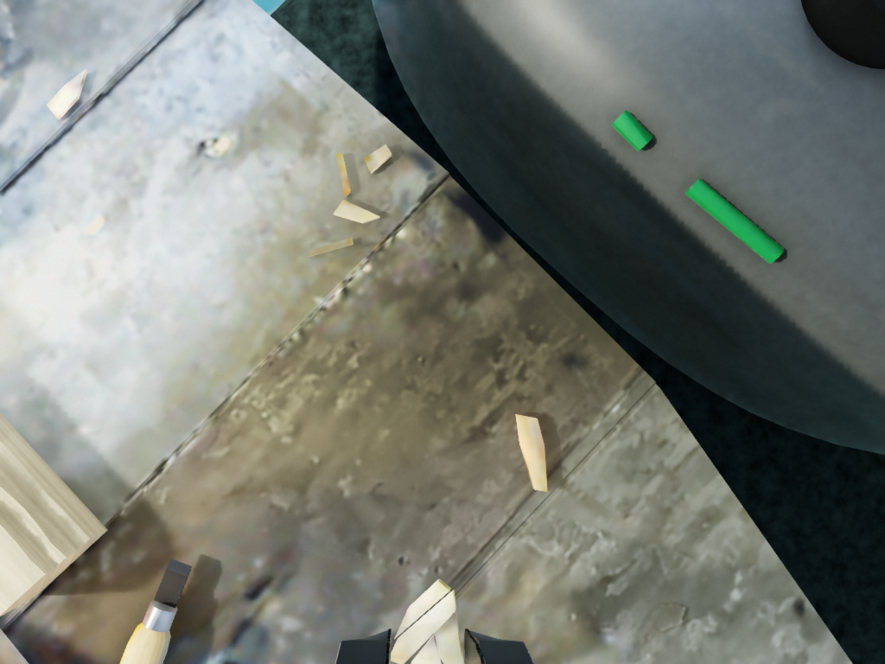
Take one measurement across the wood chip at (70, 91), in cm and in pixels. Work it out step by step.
Actual size ≈ 1.6 cm
Opposite edges: (52, 112), (86, 76)
Apparent size = √((86 − 52)² + (112 − 76)²) = 50 px
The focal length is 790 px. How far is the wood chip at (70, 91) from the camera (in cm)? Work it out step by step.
Distance = focal length × actual size ÷ apparent size = 790 × 1.6 ÷ 50 = 25.3 cm
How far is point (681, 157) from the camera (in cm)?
29.7
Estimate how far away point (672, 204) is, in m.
0.309
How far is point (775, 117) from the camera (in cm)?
28.4
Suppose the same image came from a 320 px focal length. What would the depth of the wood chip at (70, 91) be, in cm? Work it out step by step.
Distance = focal length × actual size ÷ apparent size = 320 × 1.6 ÷ 50 = 10.2 cm
